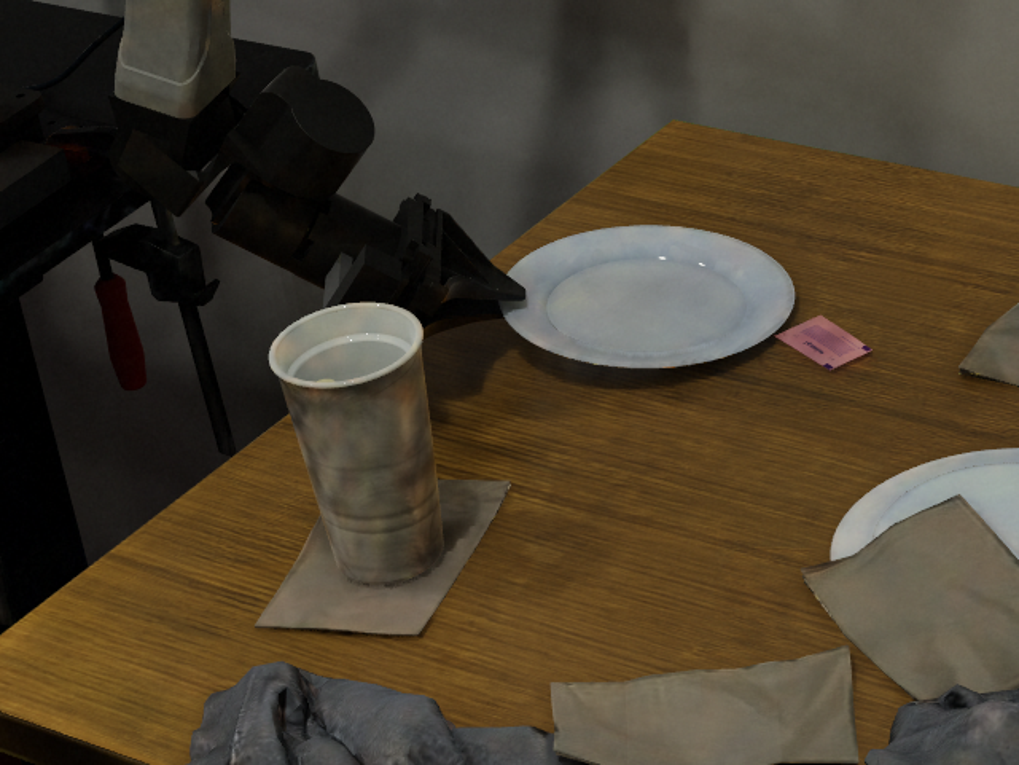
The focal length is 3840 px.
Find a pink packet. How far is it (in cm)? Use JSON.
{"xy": [825, 340], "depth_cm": 240.3}
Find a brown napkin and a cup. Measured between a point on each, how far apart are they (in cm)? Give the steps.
Brown napkin: at (760, 730), depth ≈ 206.0 cm
Cup: at (398, 509), depth ≈ 221.5 cm
Offset across the image ≈ 22.8 cm
Depth offset = 221.5 − 206.0 = 15.5 cm
Straight-line distance = √(offset across the image² + depth offset²) = √(22.8² + 15.5²) = 27.6 cm
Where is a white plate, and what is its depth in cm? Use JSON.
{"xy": [682, 306], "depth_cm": 246.1}
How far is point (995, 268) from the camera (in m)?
2.454
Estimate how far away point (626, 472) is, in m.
2.312
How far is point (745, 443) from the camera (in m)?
2.319
